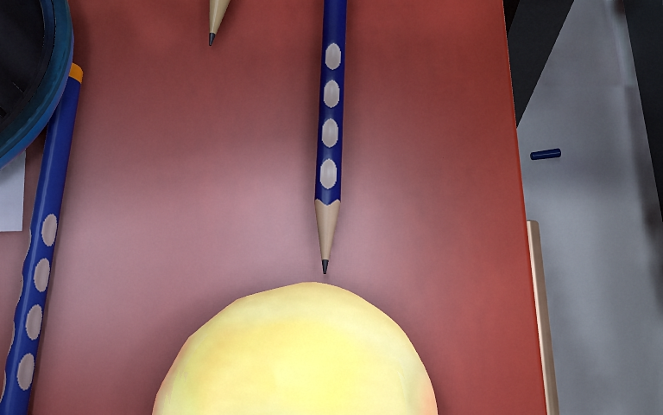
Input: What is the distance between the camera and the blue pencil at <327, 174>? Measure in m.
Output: roughly 0.230 metres
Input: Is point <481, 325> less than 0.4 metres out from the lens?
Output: yes
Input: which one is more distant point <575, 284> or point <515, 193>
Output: point <575, 284>
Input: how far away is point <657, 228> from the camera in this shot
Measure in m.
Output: roughly 1.047 metres
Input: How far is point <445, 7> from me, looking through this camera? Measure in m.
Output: roughly 0.260 metres
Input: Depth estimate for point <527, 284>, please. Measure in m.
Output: roughly 0.224 metres
